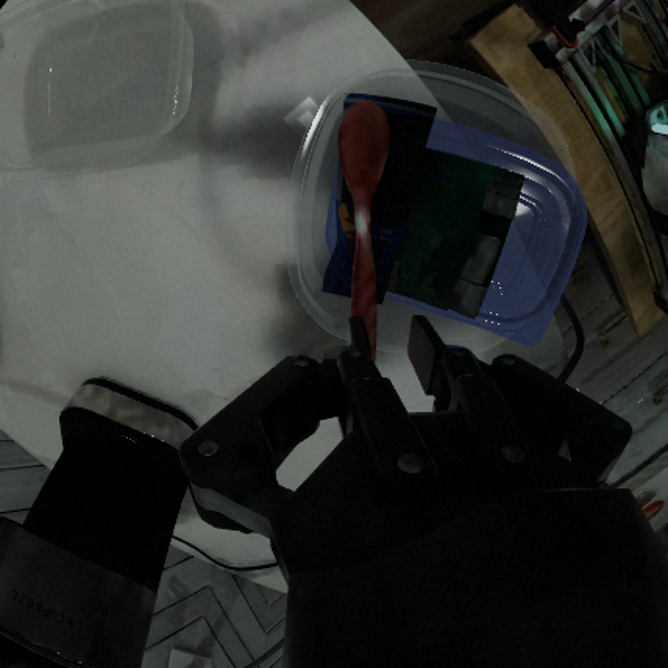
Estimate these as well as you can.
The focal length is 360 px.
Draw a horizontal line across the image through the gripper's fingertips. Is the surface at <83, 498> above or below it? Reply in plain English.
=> In the image, the surface at <83, 498> is below the gripper's fingertips.
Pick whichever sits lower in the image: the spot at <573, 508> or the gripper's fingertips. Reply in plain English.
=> In the image, the spot at <573, 508> appears lower than the gripper's fingertips.
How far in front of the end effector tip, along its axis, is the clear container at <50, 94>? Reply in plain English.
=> The forward distance from the fingertips along the gripper's pointing direction to the clear container at <50, 94> is 7.2 centimeters.
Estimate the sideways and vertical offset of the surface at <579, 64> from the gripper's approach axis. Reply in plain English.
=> In the gripper's frame, pointing the fingers straight at the surface at <579, 64> calls for a shift of 27.7 centimeters right and 25.7 centimeters up.
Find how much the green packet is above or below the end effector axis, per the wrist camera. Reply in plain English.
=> The up/down move of the end effector in its own frame that lines it up with the green packet is 3.8 centimeters up.
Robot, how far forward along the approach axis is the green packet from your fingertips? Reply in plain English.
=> In the pointing direction, the distance still to close between the jaws and the green packet is 3.9 centimeters.
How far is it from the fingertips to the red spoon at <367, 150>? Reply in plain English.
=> From the end effector fingertips to the red spoon at <367, 150> it is 9.8 centimeters.
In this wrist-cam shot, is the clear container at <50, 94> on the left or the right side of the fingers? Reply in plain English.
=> Relative to the end effector, the clear container at <50, 94> falls on the left.
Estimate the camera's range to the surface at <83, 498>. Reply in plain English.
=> The surface at <83, 498> has a depth from the camera of 31.1 centimeters.
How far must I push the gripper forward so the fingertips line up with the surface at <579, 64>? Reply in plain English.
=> The approach-axis offset between the TCP and the surface at <579, 64> is 21.4 centimeters.
